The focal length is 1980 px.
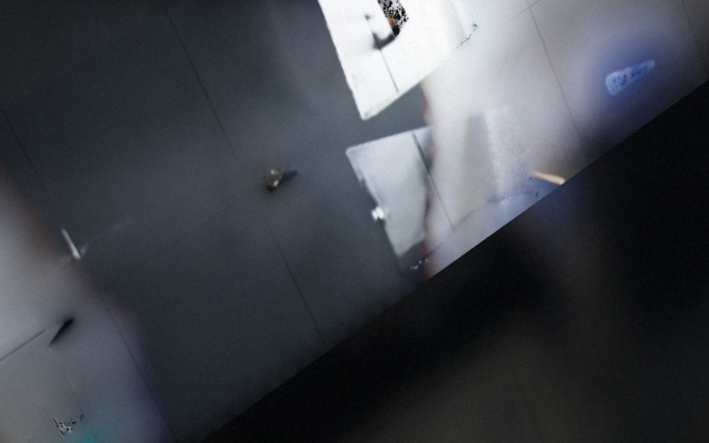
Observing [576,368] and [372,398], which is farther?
[576,368]

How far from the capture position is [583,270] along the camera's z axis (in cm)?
360.7

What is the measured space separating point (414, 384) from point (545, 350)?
284 millimetres

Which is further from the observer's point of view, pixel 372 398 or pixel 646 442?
pixel 646 442

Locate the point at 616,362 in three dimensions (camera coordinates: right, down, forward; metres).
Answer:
(0.487, 0.263, 3.687)

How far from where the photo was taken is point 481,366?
11.565ft

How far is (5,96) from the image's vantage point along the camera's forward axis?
296.5 cm

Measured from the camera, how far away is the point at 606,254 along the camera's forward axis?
3628 mm

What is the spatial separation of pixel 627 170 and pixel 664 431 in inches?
20.79

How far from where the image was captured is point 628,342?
12.121ft

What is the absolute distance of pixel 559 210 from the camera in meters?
3.55

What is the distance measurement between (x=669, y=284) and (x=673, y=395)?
0.22m

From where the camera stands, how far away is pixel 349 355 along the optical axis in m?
3.37

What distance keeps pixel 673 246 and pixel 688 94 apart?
0.938 feet

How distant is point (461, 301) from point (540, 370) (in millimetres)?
230

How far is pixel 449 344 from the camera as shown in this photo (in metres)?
3.48

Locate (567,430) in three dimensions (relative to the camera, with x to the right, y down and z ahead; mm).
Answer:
(394, 386, 3656)

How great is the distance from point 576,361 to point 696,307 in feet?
0.95

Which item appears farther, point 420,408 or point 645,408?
point 645,408

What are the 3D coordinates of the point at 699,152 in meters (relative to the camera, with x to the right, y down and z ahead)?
(0.645, -0.129, 3.702)

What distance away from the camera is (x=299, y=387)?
3.33 metres
